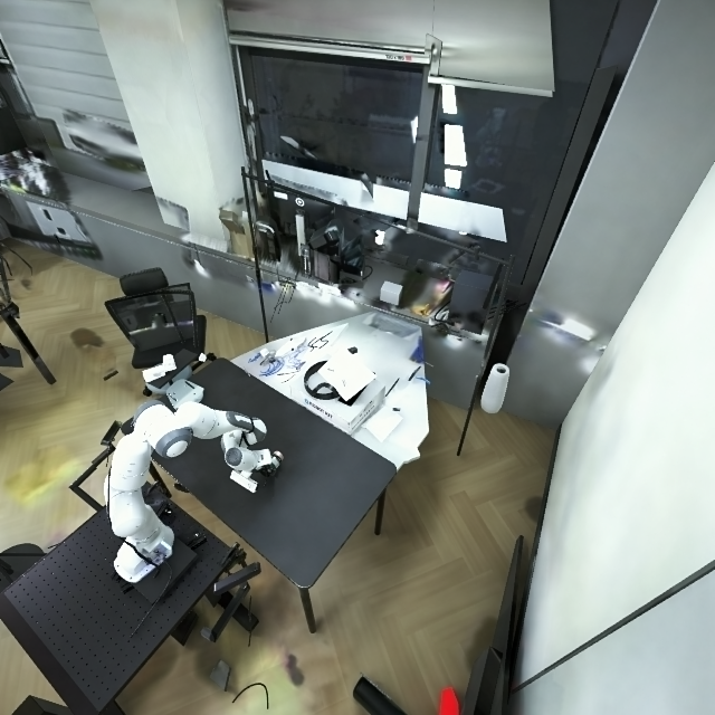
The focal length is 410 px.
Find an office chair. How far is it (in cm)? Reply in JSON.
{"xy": [154, 336], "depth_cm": 288.5}
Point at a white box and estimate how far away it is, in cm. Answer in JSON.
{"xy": [345, 421], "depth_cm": 211.4}
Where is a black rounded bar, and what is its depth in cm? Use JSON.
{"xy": [363, 689], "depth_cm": 189.2}
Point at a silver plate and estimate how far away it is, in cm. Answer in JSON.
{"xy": [180, 392], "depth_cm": 230.2}
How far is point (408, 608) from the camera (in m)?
2.22
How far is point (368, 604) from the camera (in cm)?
222.9
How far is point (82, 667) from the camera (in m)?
1.41
